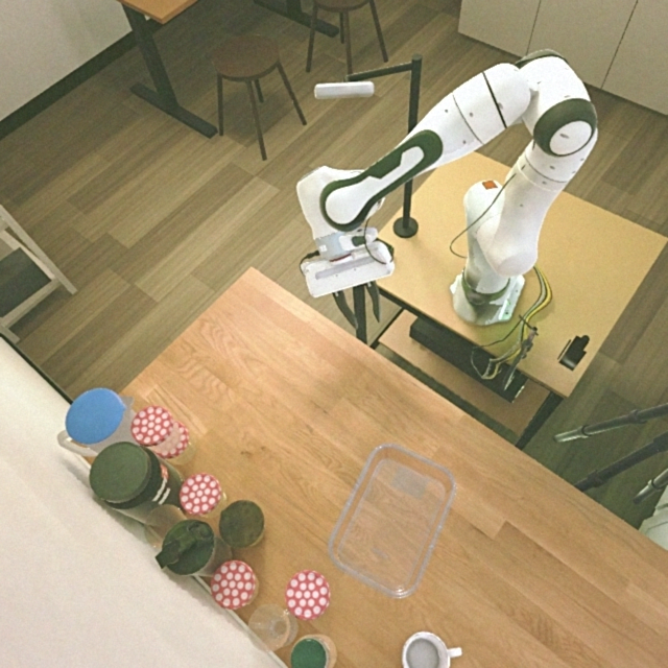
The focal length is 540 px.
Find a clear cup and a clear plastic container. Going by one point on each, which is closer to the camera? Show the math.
Clear cup: at (273, 628), depth ≈ 105.0 cm
Clear plastic container: at (390, 519), depth ≈ 116.5 cm
Depths: 105.0 < 116.5
Closer to the camera: clear cup
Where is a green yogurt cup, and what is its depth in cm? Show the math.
Position in the image: (245, 524)
Edges: (242, 500), (242, 547)
Size in the image = 547 - 500 = 47 px
True size ≈ 9.2 cm
Distance from the camera = focal length * true size / size in the image = 540 * 9.2 / 47 = 105.7 cm
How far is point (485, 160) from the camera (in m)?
1.817
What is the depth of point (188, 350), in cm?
140.3
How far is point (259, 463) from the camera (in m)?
1.247
